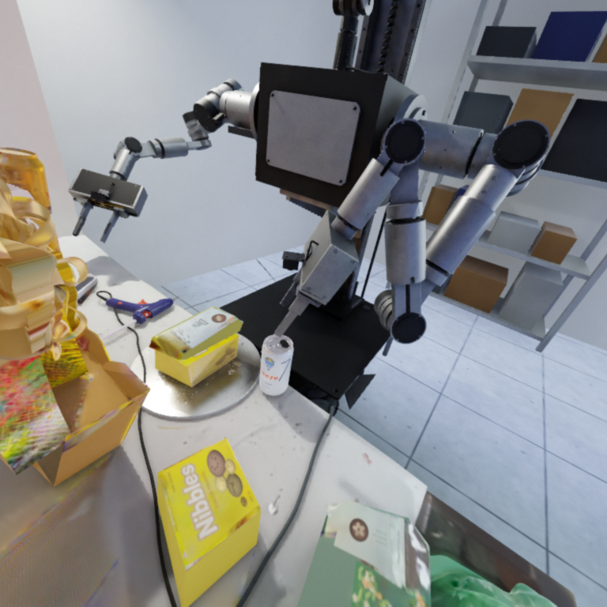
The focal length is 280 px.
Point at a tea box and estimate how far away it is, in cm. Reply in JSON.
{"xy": [214, 324], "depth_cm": 55.8}
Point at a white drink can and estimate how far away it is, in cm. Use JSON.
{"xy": [275, 354], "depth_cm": 50.1}
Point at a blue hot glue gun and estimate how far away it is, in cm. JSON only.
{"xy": [144, 311], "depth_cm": 67.7}
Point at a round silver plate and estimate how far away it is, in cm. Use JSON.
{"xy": [167, 397], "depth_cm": 51.5}
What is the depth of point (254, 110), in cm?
65.0
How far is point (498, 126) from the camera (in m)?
1.566
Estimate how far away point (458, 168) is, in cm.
50.8
